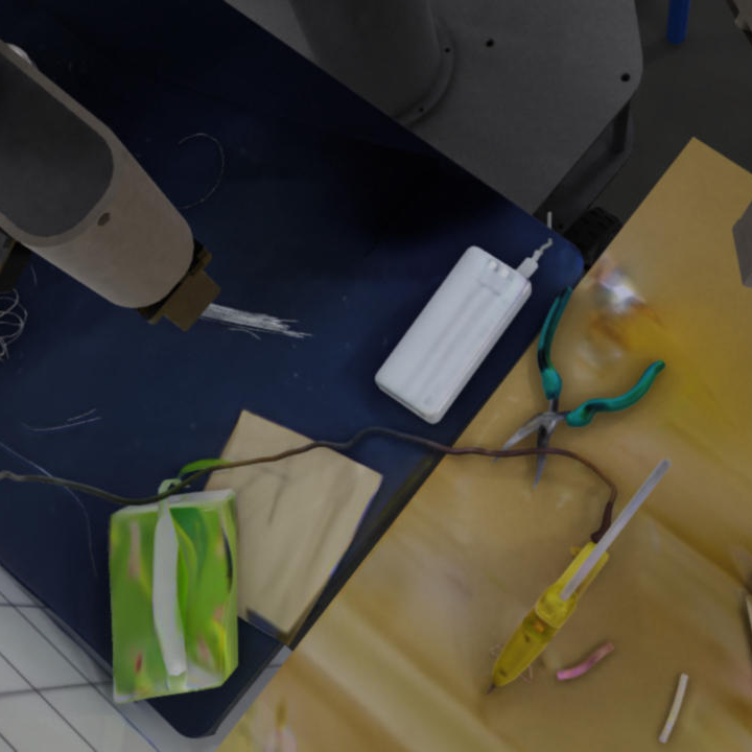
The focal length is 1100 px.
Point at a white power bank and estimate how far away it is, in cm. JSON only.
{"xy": [449, 354], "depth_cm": 95.3}
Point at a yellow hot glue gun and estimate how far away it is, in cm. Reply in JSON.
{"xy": [527, 637], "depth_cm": 84.4}
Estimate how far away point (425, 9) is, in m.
1.303
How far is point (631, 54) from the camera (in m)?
1.404
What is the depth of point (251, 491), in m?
0.985
